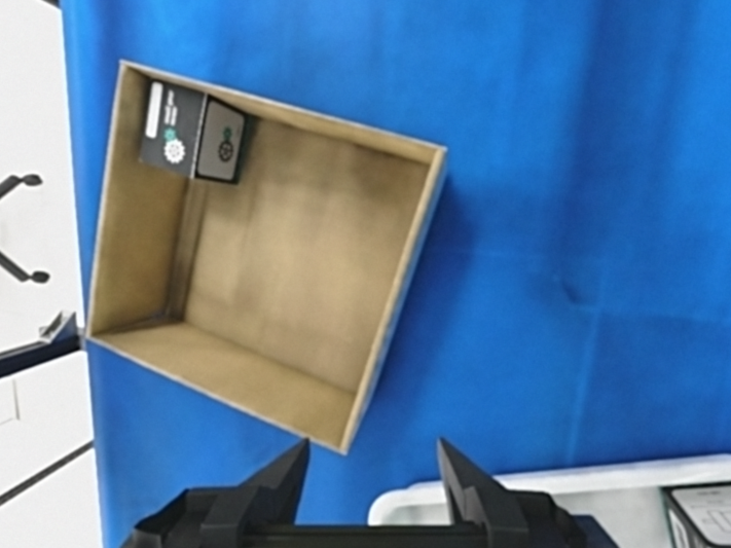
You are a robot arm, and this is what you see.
camera range to the black box at (x=192, y=124): 0.24 metres
camera-to-brown cardboard box at (x=301, y=325) distance: 0.30 metres
pixel (x=250, y=36) camera range: 0.28 metres
camera-to-pixel (x=178, y=24) distance: 0.29 metres
pixel (x=557, y=37) z distance from camera: 0.23 metres
depth of pixel (x=160, y=326): 0.32 metres
point-to-point distance the brown cardboard box at (x=301, y=325)–the black box at (x=192, y=124): 0.17 metres
